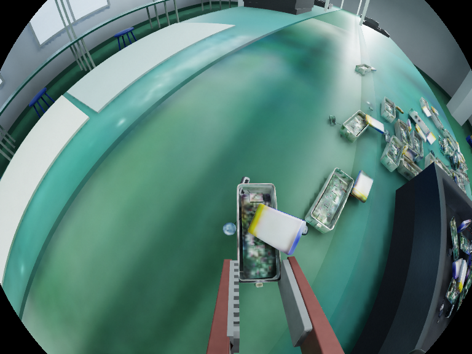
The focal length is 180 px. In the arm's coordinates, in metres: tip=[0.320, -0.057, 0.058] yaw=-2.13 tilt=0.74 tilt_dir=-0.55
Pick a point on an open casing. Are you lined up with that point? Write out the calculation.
Open casing: at (391, 150)
Where the gripper would land if it went straight down: (258, 272)
Error right in the image ≈ 0.190 m
Error up in the image ≈ 0.115 m
Image right, in the arm's axes = (cos(yaw), sin(yaw)) = (cos(-2.13), sin(-2.13)) = (-0.531, -0.848)
Image up, in the arm's axes = (-sin(yaw), cos(yaw)) = (0.848, -0.531)
Move = error right * image right + error up * image up = 0.190 * (-0.531, -0.848) + 0.115 * (0.848, -0.531) = (-0.003, -0.222) m
Goal = tip + move = (0.320, -0.057) + (-0.003, -0.222) = (0.317, -0.279) m
Length of the move = sqrt((-0.003)^2 + (-0.222)^2) = 0.222 m
Lined up (within 0.02 m)? 0.222 >= 0.02, so no
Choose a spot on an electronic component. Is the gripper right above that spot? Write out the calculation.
Electronic component: at (257, 235)
Where the gripper would land if it went straight down: (258, 272)
Error right in the image ≈ -0.001 m
Error up in the image ≈ 0.020 m
Image right, in the arm's axes = (cos(yaw), sin(yaw)) = (cos(-2.13), sin(-2.13)) = (-0.531, -0.848)
Image up, in the arm's axes = (-sin(yaw), cos(yaw)) = (0.848, -0.531)
Move = error right * image right + error up * image up = -0.001 * (-0.531, -0.848) + 0.020 * (0.848, -0.531) = (0.017, -0.010) m
Goal = tip + move = (0.320, -0.057) + (0.017, -0.010) = (0.337, -0.067) m
Length of the move = sqrt(0.017^2 + (-0.010)^2) = 0.01972 m
Lined up (within 0.02 m)? 0.01972 < 0.02, so yes
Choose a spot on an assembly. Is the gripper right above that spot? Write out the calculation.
Assembly: at (339, 182)
Where the gripper would land if it went straight down: (258, 272)
Error right in the image ≈ 0.089 m
Error up in the image ≈ 0.073 m
Image right, in the arm's axes = (cos(yaw), sin(yaw)) = (cos(-2.13), sin(-2.13)) = (-0.531, -0.848)
Image up, in the arm's axes = (-sin(yaw), cos(yaw)) = (0.848, -0.531)
Move = error right * image right + error up * image up = 0.089 * (-0.531, -0.848) + 0.073 * (0.848, -0.531) = (0.015, -0.114) m
Goal = tip + move = (0.320, -0.057) + (0.015, -0.114) = (0.335, -0.171) m
Length of the move = sqrt(0.015^2 + (-0.114)^2) = 0.115 m
Lined up (within 0.02 m)? 0.115 >= 0.02, so no
